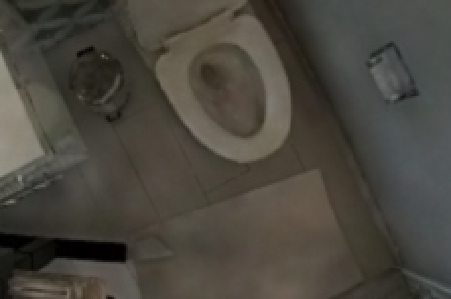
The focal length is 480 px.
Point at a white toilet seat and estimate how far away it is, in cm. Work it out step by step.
Position in the image: (195, 119)
Edge pixels: (195, 23), (263, 159)
Apparent size = sqrt((263 - 195)**2 + (159 - 23)**2) = 152 px
True size ~ 45.5 cm
Depth = focal length * true size / apparent size = 480 * 45.5 / 152 = 143.7 cm
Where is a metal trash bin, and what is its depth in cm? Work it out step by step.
Position in the image: (107, 91)
Edge pixels: (86, 104), (116, 59)
Apparent size = sqrt((116 - 86)**2 + (104 - 59)**2) = 54 px
True size ~ 18.2 cm
Depth = focal length * true size / apparent size = 480 * 18.2 / 54 = 161.8 cm
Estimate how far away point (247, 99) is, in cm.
152.6
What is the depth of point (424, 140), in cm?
118.4
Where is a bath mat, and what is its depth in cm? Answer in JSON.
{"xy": [245, 268], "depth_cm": 175.9}
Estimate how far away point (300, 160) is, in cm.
182.0
